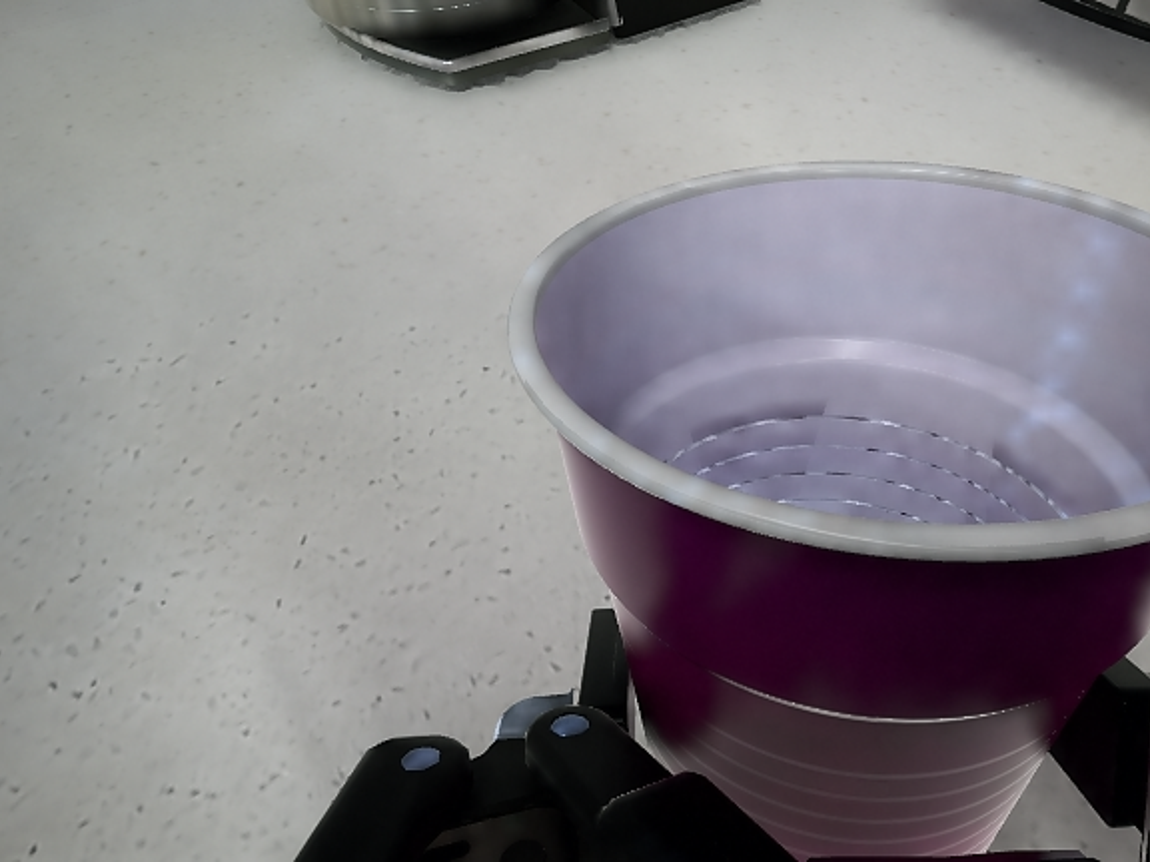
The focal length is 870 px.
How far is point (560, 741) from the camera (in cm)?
10.9
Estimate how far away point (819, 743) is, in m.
0.101
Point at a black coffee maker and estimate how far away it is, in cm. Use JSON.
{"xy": [560, 34], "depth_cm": 42.1}
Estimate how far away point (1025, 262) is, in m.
0.135
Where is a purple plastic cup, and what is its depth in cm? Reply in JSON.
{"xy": [943, 515], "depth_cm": 16.1}
